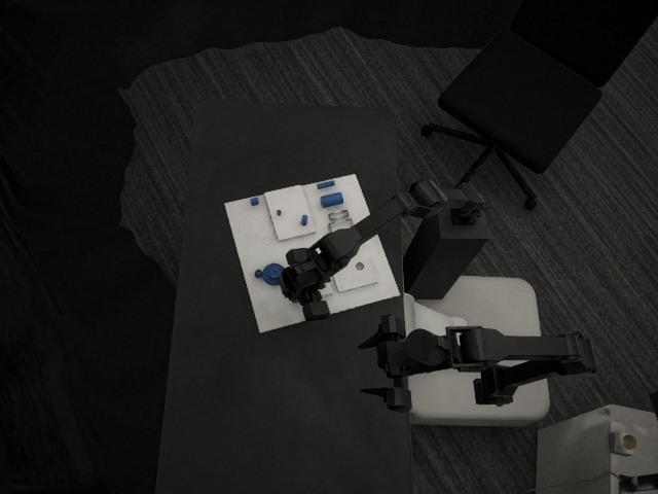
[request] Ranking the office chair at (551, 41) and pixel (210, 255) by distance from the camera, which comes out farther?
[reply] the office chair at (551, 41)
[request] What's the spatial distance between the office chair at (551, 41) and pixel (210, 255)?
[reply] 1.61 m
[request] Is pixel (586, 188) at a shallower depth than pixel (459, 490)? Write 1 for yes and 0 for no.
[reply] 0
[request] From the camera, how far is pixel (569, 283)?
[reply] 2.56 m
